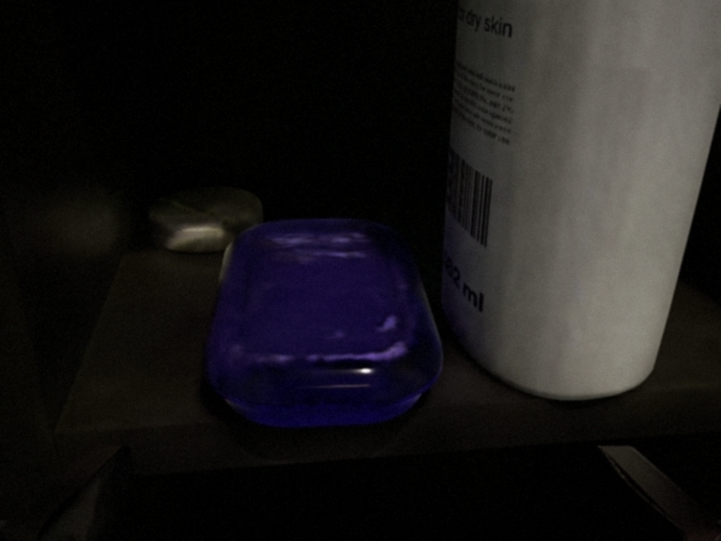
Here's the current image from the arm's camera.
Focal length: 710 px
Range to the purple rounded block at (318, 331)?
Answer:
8.0in.
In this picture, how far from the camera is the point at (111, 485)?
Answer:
4.6in.
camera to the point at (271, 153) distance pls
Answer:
14.4in.
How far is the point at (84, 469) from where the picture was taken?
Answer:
4.5in.
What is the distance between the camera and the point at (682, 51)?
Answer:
6.4in.
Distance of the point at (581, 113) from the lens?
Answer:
6.7in.
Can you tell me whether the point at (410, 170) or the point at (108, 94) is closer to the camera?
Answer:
The point at (108, 94).
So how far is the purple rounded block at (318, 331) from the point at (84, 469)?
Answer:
3.8in.
